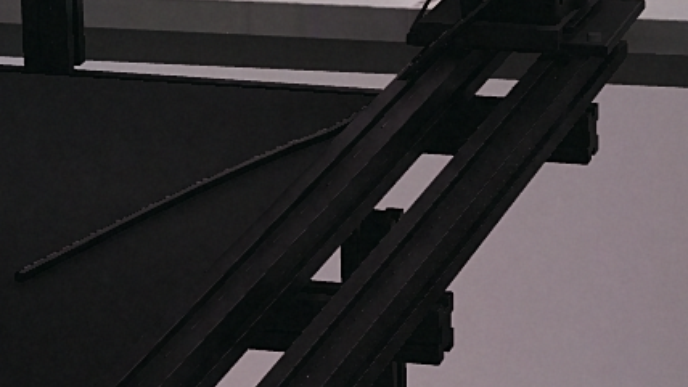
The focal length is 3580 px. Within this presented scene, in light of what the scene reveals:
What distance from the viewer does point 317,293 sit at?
184.3 centimetres

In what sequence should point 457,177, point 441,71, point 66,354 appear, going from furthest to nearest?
point 441,71 > point 457,177 > point 66,354

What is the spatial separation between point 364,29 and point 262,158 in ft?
1.05

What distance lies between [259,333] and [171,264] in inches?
4.20

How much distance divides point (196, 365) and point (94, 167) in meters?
0.36

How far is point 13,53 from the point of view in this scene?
2443 mm

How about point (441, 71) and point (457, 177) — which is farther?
point (441, 71)

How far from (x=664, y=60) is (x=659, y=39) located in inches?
2.91

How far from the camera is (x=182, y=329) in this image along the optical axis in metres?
1.71

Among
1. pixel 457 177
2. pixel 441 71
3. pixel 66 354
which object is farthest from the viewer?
pixel 441 71

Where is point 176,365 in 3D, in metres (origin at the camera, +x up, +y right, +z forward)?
(-0.079, -0.078, 1.656)

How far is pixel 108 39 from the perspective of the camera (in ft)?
7.95

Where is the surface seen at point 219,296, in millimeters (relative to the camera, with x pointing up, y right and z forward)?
(-50, -61, 1758)

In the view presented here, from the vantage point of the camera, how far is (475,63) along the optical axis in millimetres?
2176

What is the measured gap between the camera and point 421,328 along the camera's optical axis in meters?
1.82

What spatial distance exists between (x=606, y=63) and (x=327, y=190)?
34.1cm

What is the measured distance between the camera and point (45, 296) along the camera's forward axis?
1.82 metres

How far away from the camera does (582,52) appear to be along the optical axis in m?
2.12

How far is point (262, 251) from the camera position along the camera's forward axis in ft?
5.97

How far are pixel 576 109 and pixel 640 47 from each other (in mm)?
185

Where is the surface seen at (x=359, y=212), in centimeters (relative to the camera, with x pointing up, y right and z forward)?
(-1.0, 0.8, 193.2)
